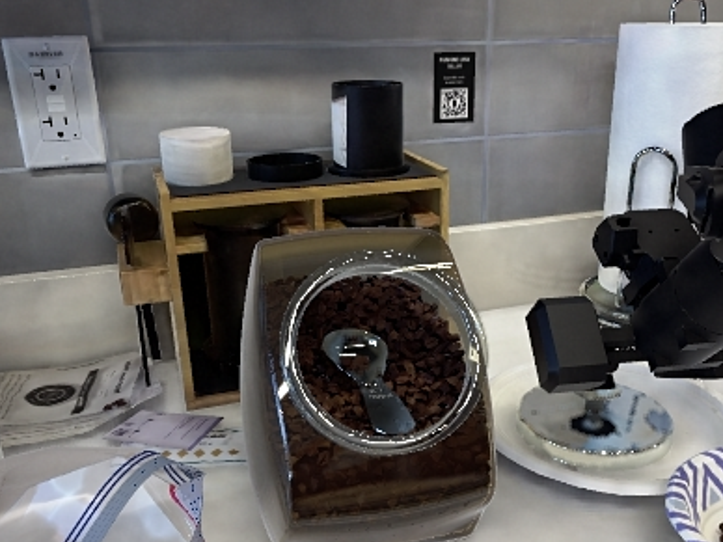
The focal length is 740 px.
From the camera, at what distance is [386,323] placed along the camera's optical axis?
54.8 centimetres

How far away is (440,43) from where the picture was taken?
0.795 meters

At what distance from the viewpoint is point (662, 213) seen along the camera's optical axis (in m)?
0.510

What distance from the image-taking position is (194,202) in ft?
2.040

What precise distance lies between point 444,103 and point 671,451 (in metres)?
0.436

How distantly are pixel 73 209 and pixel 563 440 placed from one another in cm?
50.2

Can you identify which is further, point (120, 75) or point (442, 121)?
point (442, 121)

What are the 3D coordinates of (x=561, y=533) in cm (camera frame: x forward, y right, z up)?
(49.3, 13.7, -17.9)

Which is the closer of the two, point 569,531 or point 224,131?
point 569,531

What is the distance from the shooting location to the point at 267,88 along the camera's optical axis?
75.4cm

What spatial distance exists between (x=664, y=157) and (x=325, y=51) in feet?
1.180

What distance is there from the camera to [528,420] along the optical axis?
1.979 ft

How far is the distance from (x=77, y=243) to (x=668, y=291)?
55.3cm

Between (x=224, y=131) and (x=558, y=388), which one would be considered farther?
(x=224, y=131)

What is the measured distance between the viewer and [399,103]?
2.260 ft

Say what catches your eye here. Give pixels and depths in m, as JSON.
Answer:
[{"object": "glass container", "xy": [325, 507], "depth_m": 0.417}, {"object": "patterned paper bowl", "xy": [703, 492], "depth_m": 0.490}, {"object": "black holder", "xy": [368, 103], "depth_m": 0.672}, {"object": "small white jar", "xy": [187, 149], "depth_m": 0.656}, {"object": "black spoon", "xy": [371, 384], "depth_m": 0.483}, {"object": "silver lid", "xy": [572, 440], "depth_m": 0.570}]

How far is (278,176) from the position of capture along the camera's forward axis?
67.2cm

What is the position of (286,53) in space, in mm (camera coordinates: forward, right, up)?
(749, -74, 217)
